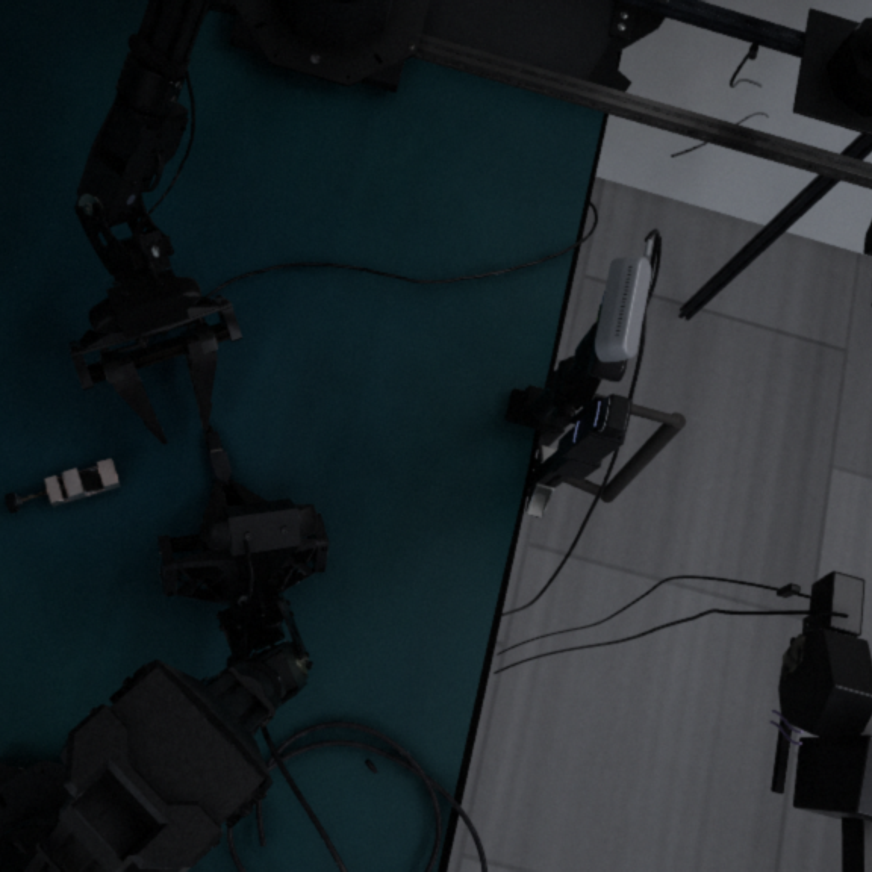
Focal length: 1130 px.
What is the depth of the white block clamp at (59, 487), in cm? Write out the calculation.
Actual size ~ 10.3 cm
Opposite edges: (6, 504), (116, 471)
Apparent size = sqrt((116 - 6)**2 + (504 - 471)**2) = 115 px
Distance from the camera = focal length * actual size / apparent size = 1130 * 10.3 / 115 = 101.2 cm
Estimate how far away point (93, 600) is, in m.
1.055
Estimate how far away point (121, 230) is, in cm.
115.3
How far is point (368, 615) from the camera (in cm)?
108.4
